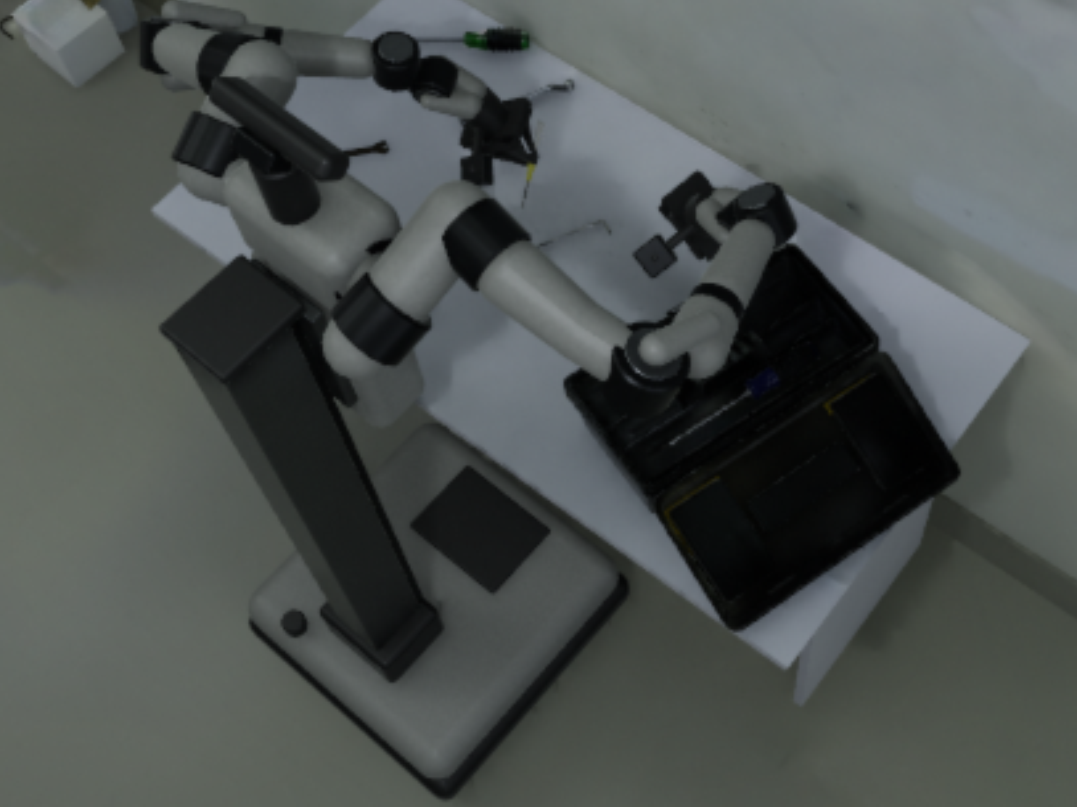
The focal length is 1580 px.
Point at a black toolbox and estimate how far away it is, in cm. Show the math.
Position in the image: (811, 451)
Edges: (648, 507), (878, 347)
Size in the image = sqrt((878 - 648)^2 + (507 - 347)^2) = 280 px
True size: about 38.4 cm
Depth = focal length * true size / size in the image = 1580 * 38.4 / 280 = 216.7 cm
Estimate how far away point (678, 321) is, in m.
1.694
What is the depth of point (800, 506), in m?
2.107
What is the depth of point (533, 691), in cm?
269.2
